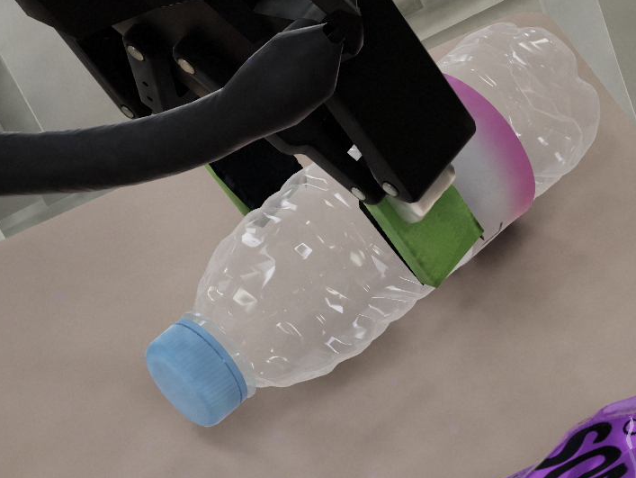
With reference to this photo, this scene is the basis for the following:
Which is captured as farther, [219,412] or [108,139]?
[219,412]

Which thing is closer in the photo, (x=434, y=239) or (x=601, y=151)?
(x=434, y=239)

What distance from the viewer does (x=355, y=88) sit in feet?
1.499

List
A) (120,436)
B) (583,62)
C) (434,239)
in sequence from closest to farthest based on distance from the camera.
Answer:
(434,239) → (120,436) → (583,62)

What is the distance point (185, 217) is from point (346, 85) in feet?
0.743

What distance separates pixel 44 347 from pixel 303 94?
236 mm

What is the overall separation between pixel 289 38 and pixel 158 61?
93 millimetres

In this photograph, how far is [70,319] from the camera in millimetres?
645

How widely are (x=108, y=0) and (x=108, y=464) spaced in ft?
0.535

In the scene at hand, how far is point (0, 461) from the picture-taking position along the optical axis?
589 mm

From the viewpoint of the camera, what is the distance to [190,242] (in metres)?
0.657

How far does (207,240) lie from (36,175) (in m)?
0.184

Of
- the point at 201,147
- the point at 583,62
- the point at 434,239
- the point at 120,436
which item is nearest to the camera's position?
the point at 201,147

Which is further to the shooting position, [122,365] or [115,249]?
[115,249]

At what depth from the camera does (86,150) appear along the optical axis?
466 millimetres

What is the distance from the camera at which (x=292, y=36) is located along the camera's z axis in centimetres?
43.1

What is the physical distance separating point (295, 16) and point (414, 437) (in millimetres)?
130

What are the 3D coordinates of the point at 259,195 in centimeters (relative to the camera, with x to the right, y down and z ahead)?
(-1.8, -1.4, 58.5)

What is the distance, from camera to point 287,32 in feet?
1.426

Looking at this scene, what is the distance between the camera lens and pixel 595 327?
0.530 m

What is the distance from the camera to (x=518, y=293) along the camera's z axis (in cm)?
55.7

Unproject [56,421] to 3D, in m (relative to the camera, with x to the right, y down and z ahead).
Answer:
(-0.084, 0.059, 0.595)

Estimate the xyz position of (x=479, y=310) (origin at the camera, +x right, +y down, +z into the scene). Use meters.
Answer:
(0.048, 0.021, 0.558)
